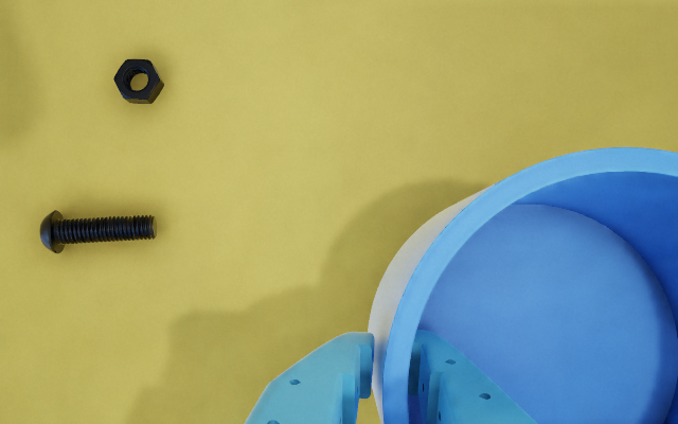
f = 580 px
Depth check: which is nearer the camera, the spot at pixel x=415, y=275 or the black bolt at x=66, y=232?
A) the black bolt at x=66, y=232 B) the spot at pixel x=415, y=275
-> B) the spot at pixel x=415, y=275
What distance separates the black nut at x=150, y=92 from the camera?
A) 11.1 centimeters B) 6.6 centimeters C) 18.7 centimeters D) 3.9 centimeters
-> C) 18.7 centimeters
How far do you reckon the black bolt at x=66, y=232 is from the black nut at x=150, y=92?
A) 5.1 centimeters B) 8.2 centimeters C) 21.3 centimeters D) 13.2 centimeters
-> A) 5.1 centimeters
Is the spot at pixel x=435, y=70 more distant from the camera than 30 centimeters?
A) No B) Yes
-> A) No
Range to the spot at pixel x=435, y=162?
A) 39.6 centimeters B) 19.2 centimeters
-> B) 19.2 centimeters
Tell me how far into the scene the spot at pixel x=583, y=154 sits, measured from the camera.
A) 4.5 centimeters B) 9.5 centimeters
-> B) 9.5 centimeters
